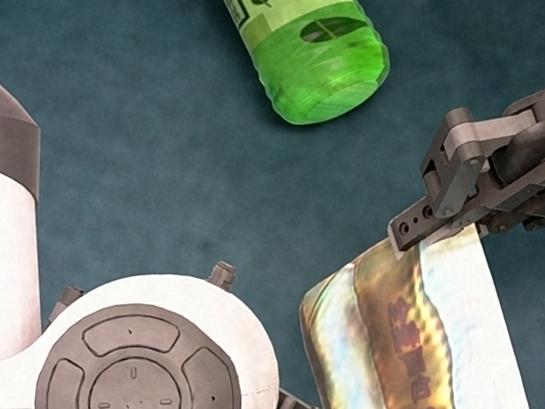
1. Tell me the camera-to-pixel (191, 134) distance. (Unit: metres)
Roughly 1.44 metres
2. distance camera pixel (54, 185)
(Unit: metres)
Roughly 1.44 metres
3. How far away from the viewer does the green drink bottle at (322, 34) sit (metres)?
Roughly 1.39 metres
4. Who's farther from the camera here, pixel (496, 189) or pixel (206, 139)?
Pixel (206, 139)
